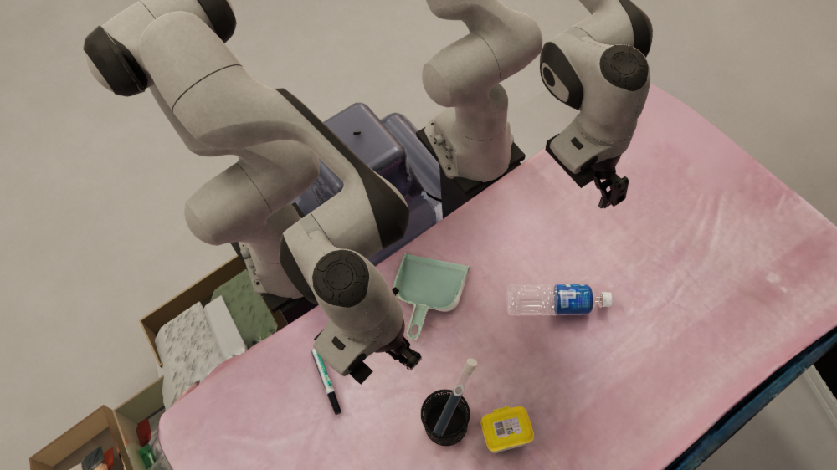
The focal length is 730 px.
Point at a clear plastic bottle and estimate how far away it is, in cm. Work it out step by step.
Position in the image: (565, 304)
Opposite edges: (506, 300), (602, 298)
Apparent size = sqrt((602 - 506)^2 + (300 - 298)^2) = 96 px
True size: about 19.6 cm
Distance = focal length * true size / apparent size = 730 * 19.6 / 96 = 149.0 cm
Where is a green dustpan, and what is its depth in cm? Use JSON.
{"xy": [432, 285], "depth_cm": 155.3}
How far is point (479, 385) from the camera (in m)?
1.447
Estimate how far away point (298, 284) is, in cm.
93.7
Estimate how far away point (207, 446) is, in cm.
141.9
